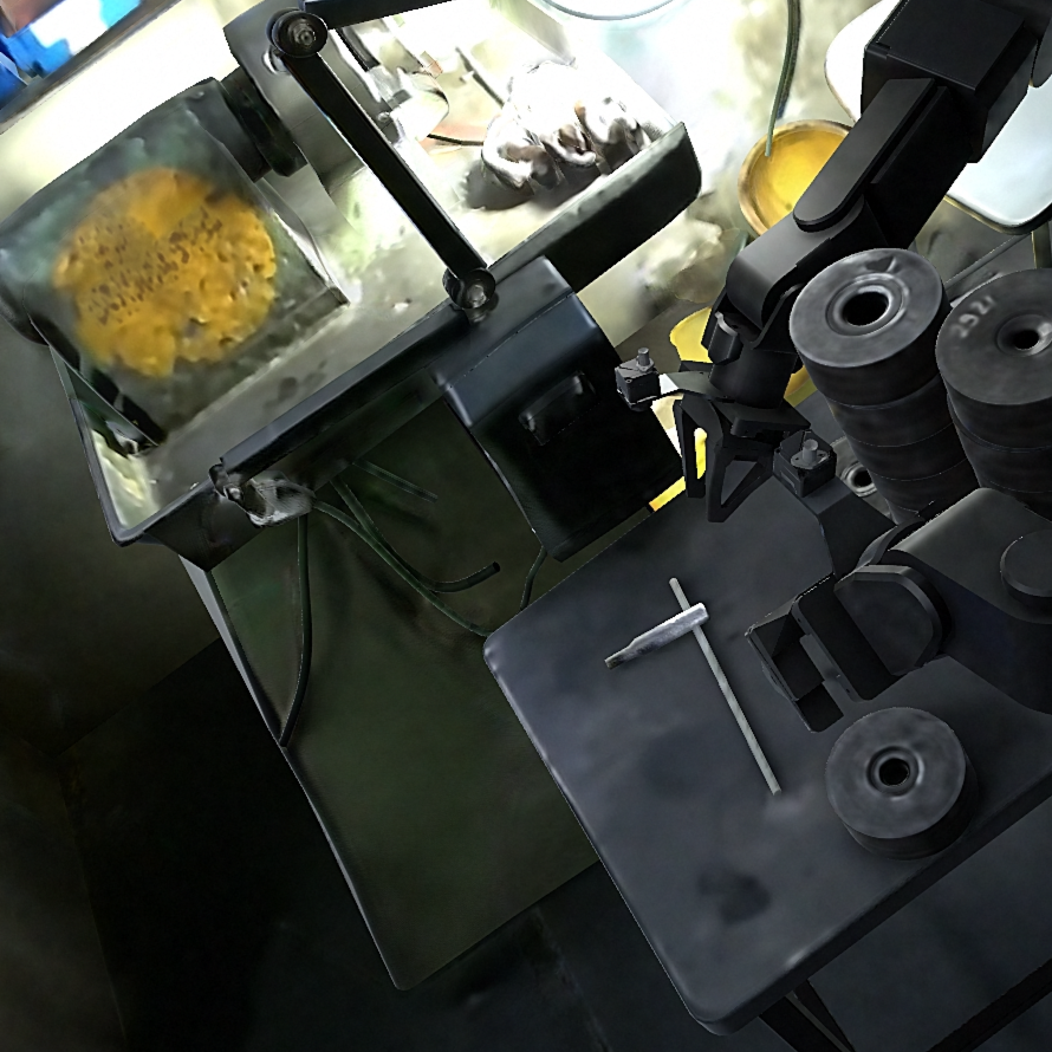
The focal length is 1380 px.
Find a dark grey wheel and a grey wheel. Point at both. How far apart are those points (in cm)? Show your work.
Dark grey wheel: pixel (872, 337), depth ≈ 84.0 cm
Grey wheel: pixel (910, 810), depth ≈ 92.4 cm
Offset across the image ≈ 30.7 cm
Depth offset = 92.4 − 84.0 = 8.4 cm
Total distance = √(offset across the image² + depth offset²) = √(30.7² + 8.4²) = 31.8 cm
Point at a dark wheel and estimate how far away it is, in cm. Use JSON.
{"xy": [1032, 380], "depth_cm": 71.7}
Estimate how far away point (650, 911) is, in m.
1.008
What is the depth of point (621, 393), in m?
1.000
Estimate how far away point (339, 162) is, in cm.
116.5
